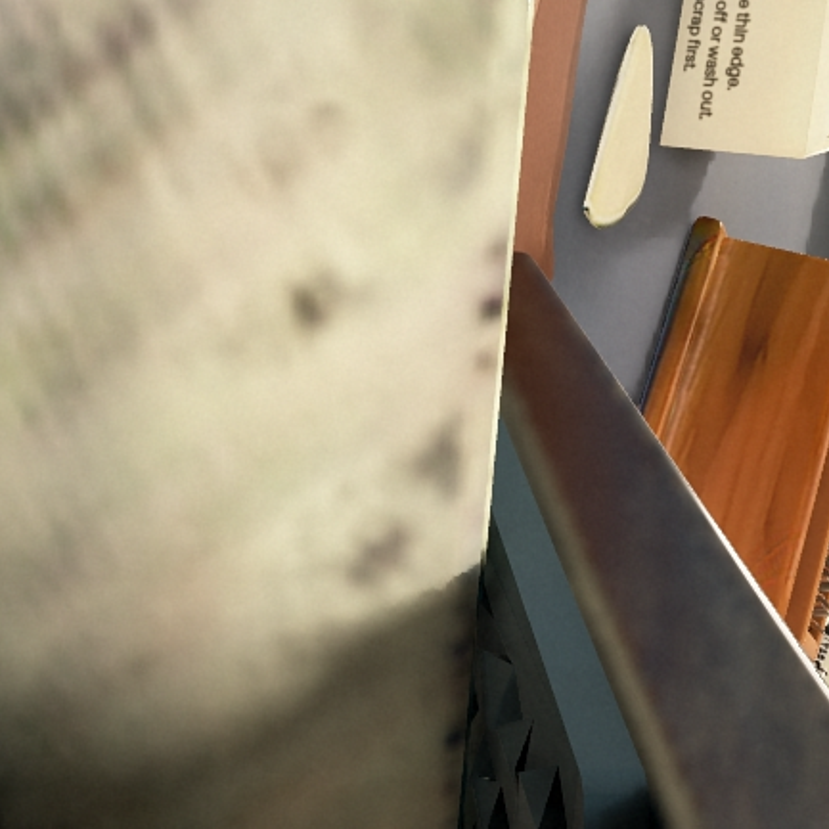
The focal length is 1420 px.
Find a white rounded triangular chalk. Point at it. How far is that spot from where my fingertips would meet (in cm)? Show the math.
Where the fingertips would meet: at (226, 389), depth ≈ 9.4 cm
White rounded triangular chalk: at (625, 152), depth ≈ 39.7 cm
Ahead = object depth - fingertip depth = 39.7 - 9.4 = 30.3 cm
Right of the fingertips ≈ 11.3 cm
Down from the fingertips ≈ -6.2 cm
Distance = sqrt(ahead^2 + right^2 + down^2) = sqrt(30.3^2 + 11.3^2 + (-6.2)^2) = 32.9 cm
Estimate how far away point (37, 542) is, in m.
0.055
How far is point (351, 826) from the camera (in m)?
0.060
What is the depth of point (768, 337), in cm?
48.3
